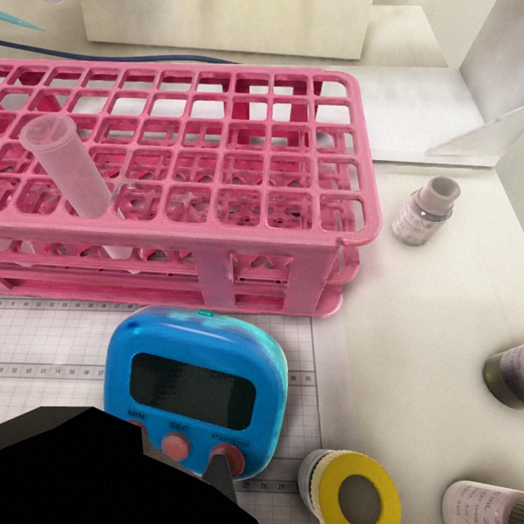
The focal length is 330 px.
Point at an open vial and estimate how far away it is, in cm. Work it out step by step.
Position in the image: (429, 199)
Opposite edges: (398, 241), (453, 180)
Span in the image = sqrt((453 - 398)^2 + (241 - 180)^2) = 82 px
True span ≈ 4.3 cm
Depth = focal length * true span / span in the image = 330 * 4.3 / 82 = 17.3 cm
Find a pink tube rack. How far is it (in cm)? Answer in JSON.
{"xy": [314, 291], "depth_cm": 14.6}
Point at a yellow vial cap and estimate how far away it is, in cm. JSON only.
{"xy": [363, 511], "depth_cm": 9.1}
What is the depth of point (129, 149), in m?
0.14
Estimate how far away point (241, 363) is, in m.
0.12
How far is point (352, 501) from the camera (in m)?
0.09
